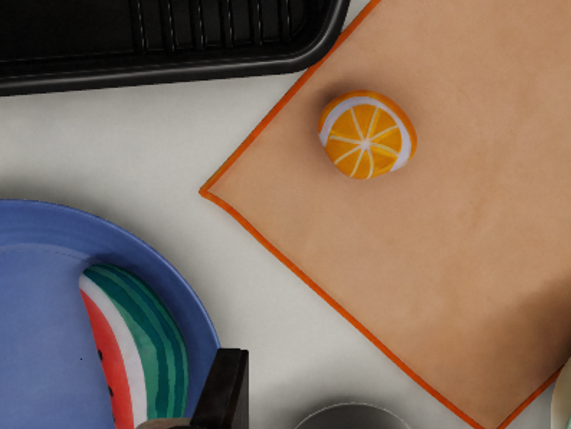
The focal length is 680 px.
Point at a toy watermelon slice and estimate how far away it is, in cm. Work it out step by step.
Pixel: (114, 294)
Opposite edges: (99, 359), (185, 338)
Size in pixels = √((185 − 99)² + (359 − 338)²) = 89 px
Real size ≈ 5.3 cm
Distance = focal length × real size ÷ size in pixels = 680 × 5.3 ÷ 89 = 40.5 cm
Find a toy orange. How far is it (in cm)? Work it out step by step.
Pixel: (371, 118)
Opposite edges: (346, 92), (386, 174)
Size in pixels = √((386 − 346)² + (174 − 92)²) = 91 px
Real size ≈ 5.4 cm
Distance = focal length × real size ÷ size in pixels = 680 × 5.4 ÷ 91 = 40.4 cm
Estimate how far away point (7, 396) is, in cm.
45.2
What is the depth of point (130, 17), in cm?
40.5
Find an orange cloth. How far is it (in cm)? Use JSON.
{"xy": [544, 203], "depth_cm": 45.4}
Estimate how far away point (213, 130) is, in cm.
42.7
